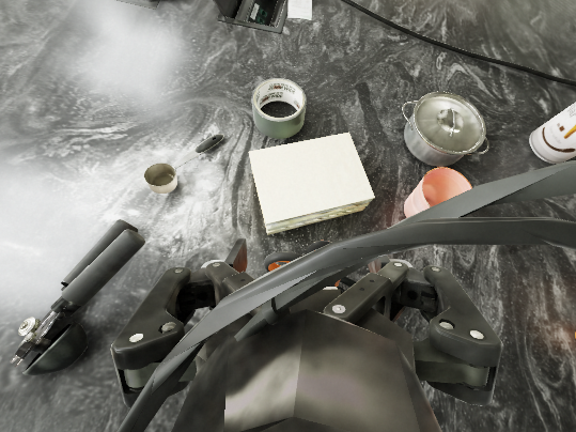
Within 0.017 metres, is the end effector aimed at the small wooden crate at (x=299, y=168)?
No
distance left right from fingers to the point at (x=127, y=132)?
The arm's lateral step to align the jaws with the point at (x=127, y=132) is 0.295 metres to the left.
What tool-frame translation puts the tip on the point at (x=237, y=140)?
Getting the fingertips onto the point at (x=237, y=140) requires moving 0.119 metres to the left, 0.061 metres up and 0.287 metres forward.
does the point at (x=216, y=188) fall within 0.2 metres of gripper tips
No
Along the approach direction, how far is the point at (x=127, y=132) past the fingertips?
Along the tool axis, the point at (x=127, y=132) sits beyond the tool tip by 0.276 metres.
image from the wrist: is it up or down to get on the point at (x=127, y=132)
In this camera frame, the fingers aim at the point at (x=127, y=132) once they move up.
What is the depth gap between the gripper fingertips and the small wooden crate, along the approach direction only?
Along the tool axis, the small wooden crate sits beyond the tool tip by 0.203 metres.
